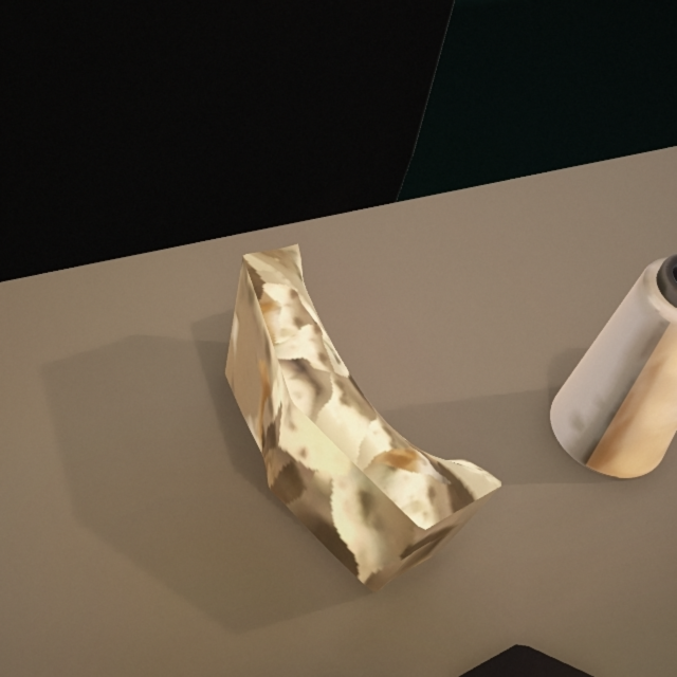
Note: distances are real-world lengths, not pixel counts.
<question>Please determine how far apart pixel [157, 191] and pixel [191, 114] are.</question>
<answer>Approximately 2.3 inches</answer>
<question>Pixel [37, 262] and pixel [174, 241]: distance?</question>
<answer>Approximately 3.8 inches</answer>
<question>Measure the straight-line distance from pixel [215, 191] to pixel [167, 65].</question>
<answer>Approximately 4.6 inches</answer>
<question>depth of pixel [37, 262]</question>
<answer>Approximately 43.3 inches</answer>
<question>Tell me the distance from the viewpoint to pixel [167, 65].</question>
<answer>Approximately 40.8 inches</answer>
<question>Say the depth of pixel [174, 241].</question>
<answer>Approximately 45.2 inches</answer>
